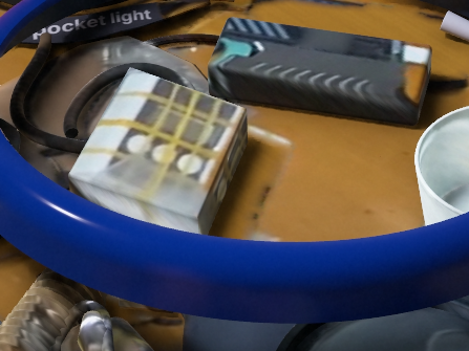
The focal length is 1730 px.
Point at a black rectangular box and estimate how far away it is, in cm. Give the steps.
Location: (329, 80)
Endpoints: (210, 55), (427, 86)
Size in pixels = sqrt((427 - 210)**2 + (86 - 55)**2) = 219 px
True size ~ 9.0 cm
Depth = focal length * true size / size in pixels = 1730 * 9.0 / 219 = 71.1 cm
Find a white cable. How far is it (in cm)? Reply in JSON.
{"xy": [459, 25], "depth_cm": 74.3}
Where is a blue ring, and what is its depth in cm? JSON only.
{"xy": [121, 264], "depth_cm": 57.1}
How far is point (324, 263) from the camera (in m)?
0.56
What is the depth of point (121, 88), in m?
0.69
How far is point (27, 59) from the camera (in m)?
0.74
